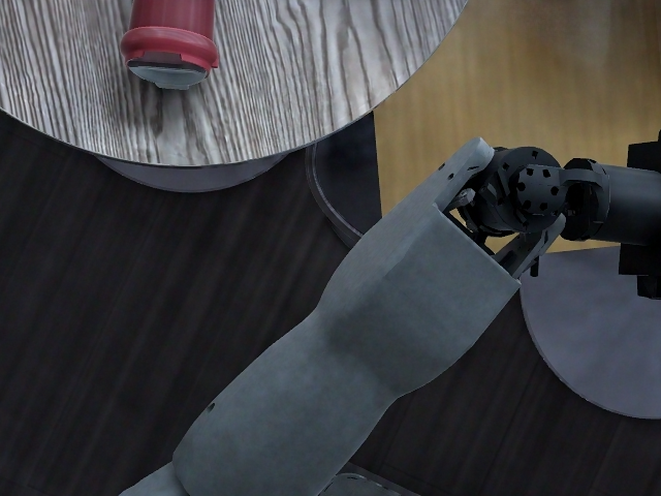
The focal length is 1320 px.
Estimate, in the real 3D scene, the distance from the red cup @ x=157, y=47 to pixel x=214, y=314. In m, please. 1.17 m
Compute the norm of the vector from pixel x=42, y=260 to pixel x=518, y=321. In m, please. 0.83 m
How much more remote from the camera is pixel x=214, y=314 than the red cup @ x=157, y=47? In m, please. 1.13 m
